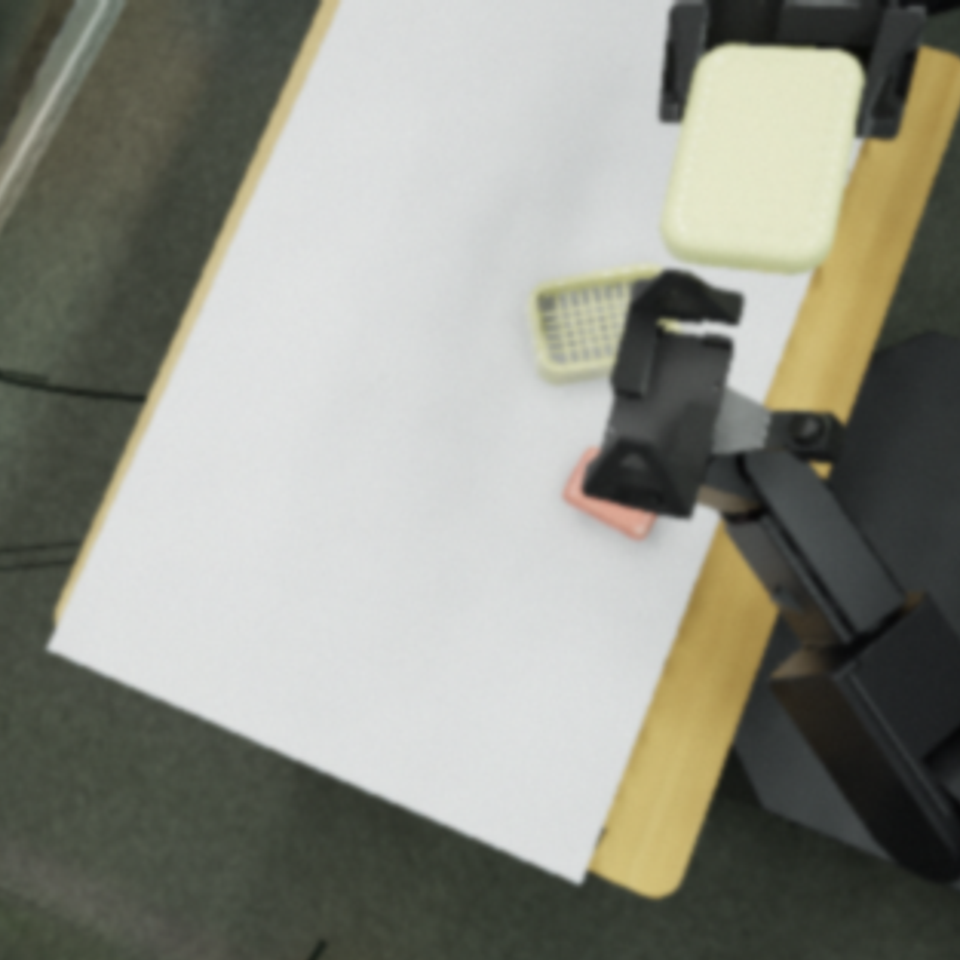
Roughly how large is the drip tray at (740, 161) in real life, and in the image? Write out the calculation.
True size ≈ 12.0 cm
Edges: (738, 269), (783, 46)
Size in the image = sqrt((783 - 738)^2 + (269 - 46)^2) = 227 px
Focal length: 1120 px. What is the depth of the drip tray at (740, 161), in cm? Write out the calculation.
Distance = focal length * true size / size in the image = 1120 * 12.0 / 227 = 59.2 cm
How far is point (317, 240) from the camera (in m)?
1.05
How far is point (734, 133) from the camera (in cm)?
56.6
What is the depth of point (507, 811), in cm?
92.8
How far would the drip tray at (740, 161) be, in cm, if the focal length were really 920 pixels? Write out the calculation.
Distance = focal length * true size / size in the image = 920 * 12.0 / 227 = 48.6 cm
